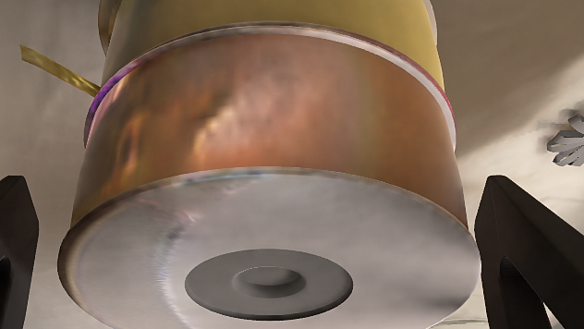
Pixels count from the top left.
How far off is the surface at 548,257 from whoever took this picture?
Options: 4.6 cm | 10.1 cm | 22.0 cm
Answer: 10.1 cm
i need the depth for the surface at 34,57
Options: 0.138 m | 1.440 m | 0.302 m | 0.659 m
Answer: 0.138 m
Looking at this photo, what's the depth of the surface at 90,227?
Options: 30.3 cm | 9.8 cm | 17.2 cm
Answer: 9.8 cm
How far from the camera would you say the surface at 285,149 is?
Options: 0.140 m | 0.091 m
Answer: 0.091 m
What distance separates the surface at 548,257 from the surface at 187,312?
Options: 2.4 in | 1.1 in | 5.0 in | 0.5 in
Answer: 2.4 in
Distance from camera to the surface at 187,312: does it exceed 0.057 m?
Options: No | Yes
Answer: Yes
